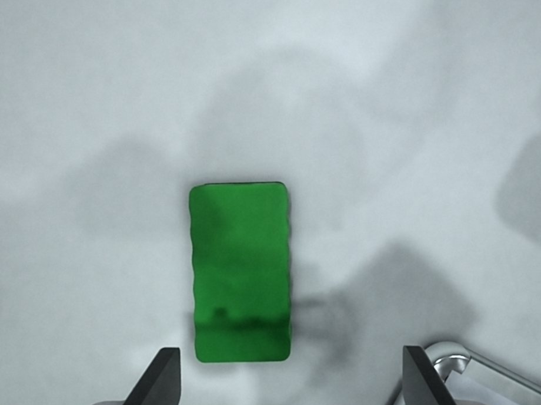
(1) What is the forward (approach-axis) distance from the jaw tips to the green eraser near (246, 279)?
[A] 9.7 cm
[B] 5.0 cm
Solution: B
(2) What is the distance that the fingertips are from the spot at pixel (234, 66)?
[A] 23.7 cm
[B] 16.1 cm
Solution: B
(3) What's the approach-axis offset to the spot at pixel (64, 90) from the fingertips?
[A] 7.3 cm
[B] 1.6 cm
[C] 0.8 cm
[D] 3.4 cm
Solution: A
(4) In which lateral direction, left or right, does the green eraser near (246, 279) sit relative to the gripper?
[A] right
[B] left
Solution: B
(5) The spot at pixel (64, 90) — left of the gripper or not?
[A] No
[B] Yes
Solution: B
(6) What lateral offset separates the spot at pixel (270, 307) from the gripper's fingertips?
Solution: Left 1.4 cm
